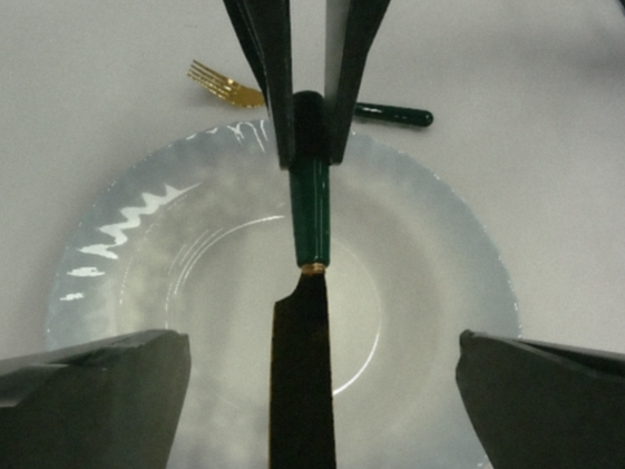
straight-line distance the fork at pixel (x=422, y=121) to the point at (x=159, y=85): 8 inches.
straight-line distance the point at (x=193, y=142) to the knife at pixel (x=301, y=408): 7 inches.
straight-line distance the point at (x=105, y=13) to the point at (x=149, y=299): 13 inches.
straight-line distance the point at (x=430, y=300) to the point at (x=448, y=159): 5 inches.
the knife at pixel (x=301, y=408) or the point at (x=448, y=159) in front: The knife at pixel (x=301, y=408).
